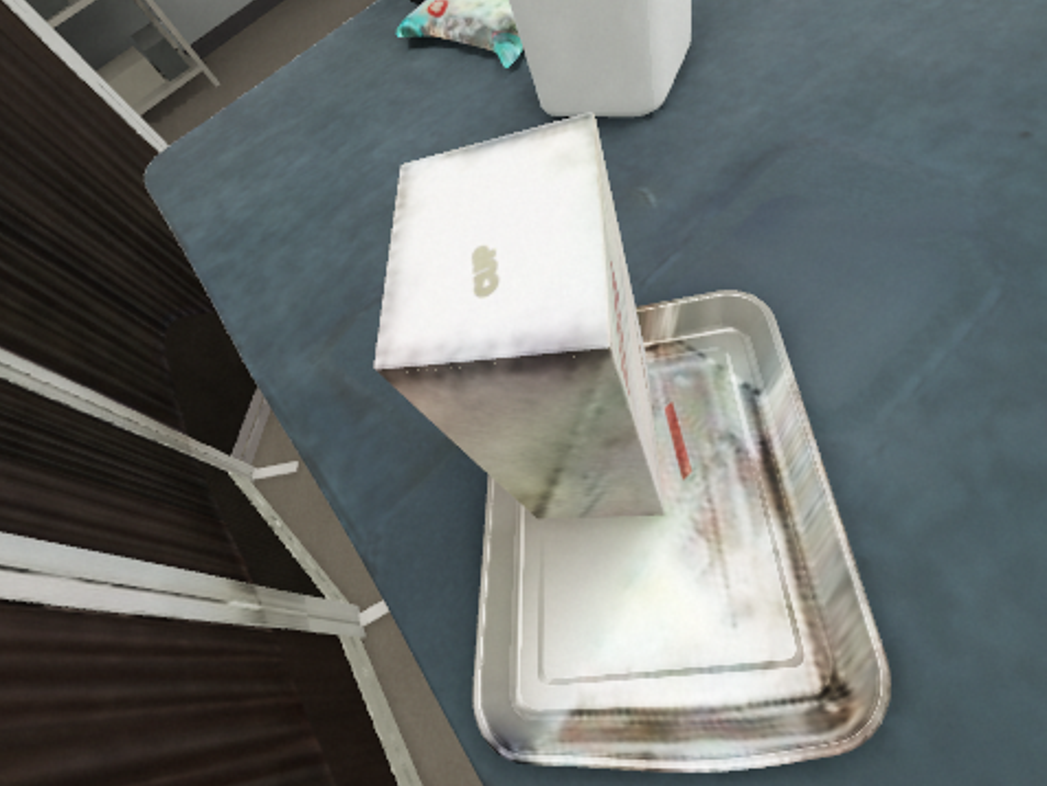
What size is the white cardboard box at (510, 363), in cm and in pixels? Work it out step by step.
Physical span ≈ 19.7 cm
Edges: (464, 147), (543, 517)
Span in pixels = √((543 - 464)² + (517 - 147)²) = 378 px
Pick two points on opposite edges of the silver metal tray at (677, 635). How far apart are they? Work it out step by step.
Physical span ≈ 19.4 cm
Edges: (480, 579), (838, 511)
Span in pixels = √((838 - 480)² + (579 - 511)²) = 364 px
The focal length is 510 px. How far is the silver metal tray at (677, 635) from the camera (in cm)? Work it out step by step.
Depth = focal length × physical span / span in pixels = 510 × 19.4 / 364 = 27.2 cm
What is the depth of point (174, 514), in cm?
87.0
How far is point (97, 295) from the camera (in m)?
1.019
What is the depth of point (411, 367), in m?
0.163
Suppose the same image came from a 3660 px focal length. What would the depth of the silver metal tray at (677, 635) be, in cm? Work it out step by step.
Depth = focal length × physical span / span in pixels = 3660 × 19.4 / 364 = 195.1 cm
